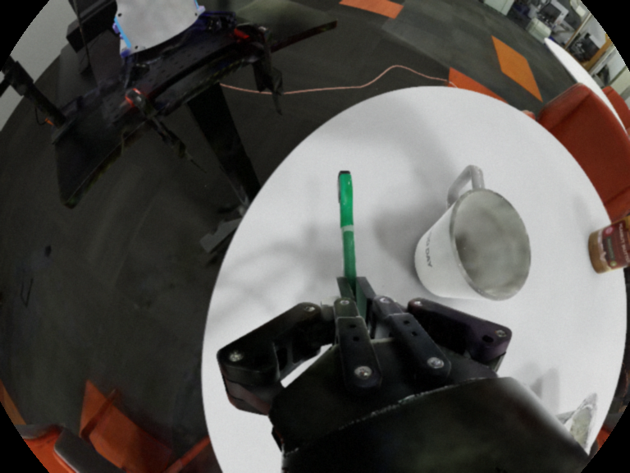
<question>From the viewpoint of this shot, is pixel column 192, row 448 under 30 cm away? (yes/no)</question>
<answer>No</answer>
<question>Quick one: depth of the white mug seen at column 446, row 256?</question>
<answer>16.4 cm, roughly.</answer>
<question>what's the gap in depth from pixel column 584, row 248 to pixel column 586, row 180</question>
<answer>By about 5.0 cm.</answer>
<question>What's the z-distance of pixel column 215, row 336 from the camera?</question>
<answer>Somewhere near 21.5 cm.</answer>
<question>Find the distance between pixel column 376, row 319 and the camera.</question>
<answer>Maybe 12.3 cm.</answer>
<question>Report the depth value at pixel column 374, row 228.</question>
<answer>The camera is 25.1 cm from pixel column 374, row 228.</answer>
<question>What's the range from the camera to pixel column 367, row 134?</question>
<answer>The depth is 28.6 cm.</answer>
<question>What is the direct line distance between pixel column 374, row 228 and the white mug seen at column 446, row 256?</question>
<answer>Close to 9.7 cm.</answer>
